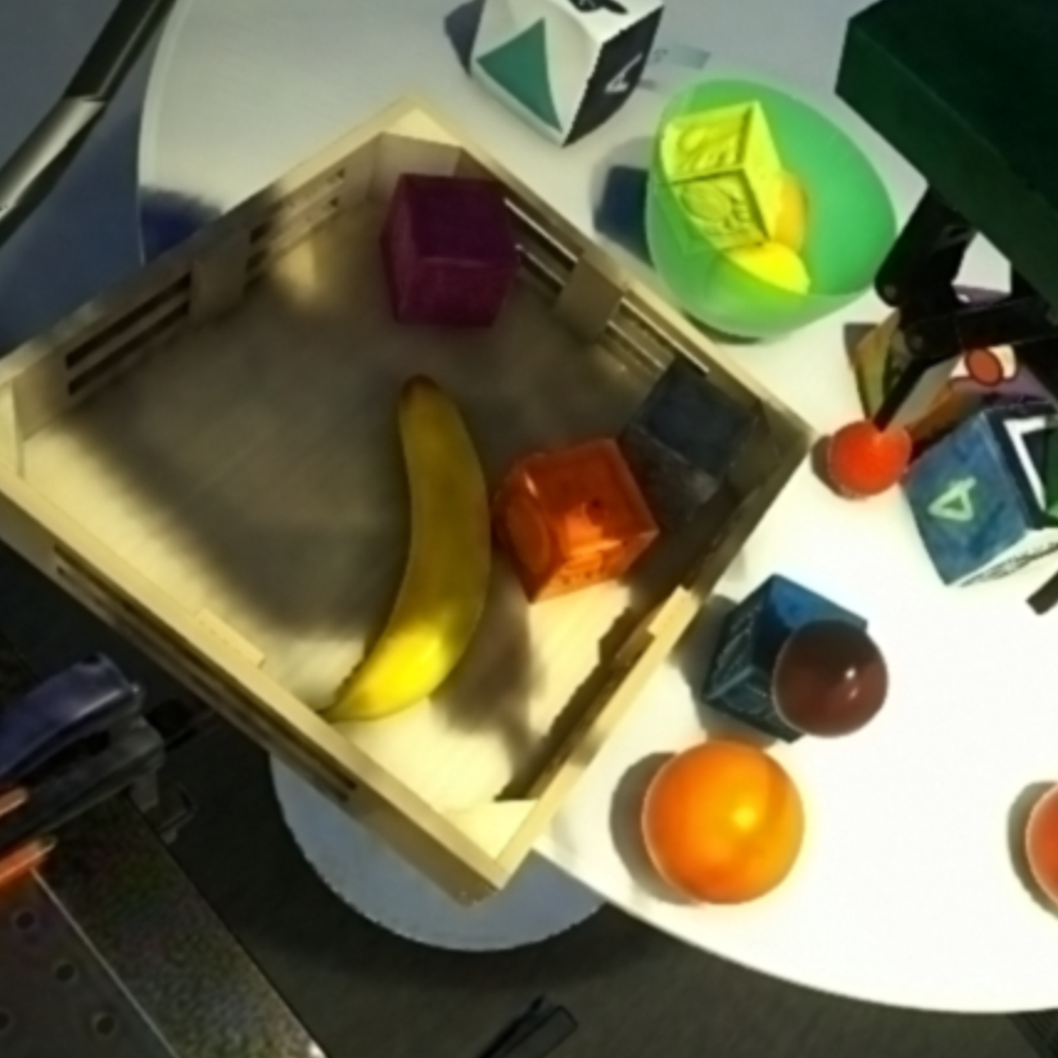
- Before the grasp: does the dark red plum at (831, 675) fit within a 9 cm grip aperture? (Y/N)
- Y
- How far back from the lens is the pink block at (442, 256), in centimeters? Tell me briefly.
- Approximately 51.9 cm.
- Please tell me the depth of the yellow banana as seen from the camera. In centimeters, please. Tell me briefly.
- Looks like 48.6 cm.
